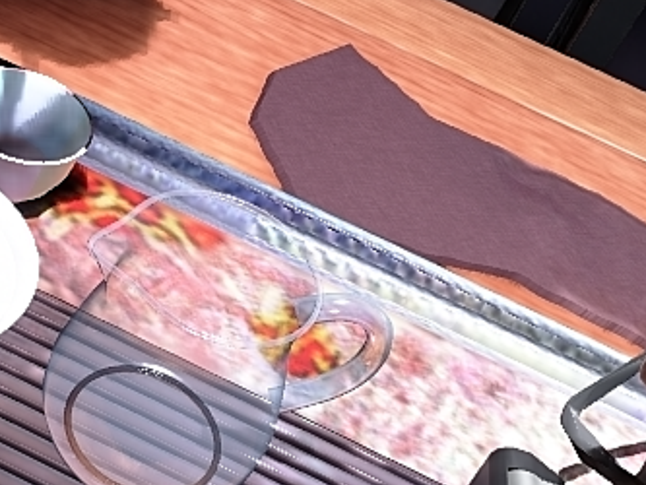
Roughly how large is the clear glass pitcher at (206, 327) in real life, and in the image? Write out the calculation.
True size ≈ 10.3 cm
Opposite edges: (56, 451), (305, 246)
Size in pixels = √((305 − 56)² + (451 − 246)²) = 323 px
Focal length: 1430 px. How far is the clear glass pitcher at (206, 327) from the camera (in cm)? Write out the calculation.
Distance = focal length × true size ÷ size in pixels = 1430 × 10.3 ÷ 323 = 45.6 cm
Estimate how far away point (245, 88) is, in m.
0.76
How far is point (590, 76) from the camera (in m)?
0.89
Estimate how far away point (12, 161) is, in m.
0.53
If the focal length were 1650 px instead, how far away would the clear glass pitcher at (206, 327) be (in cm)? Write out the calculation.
Distance = focal length × true size ÷ size in pixels = 1650 × 10.3 ÷ 323 = 52.6 cm
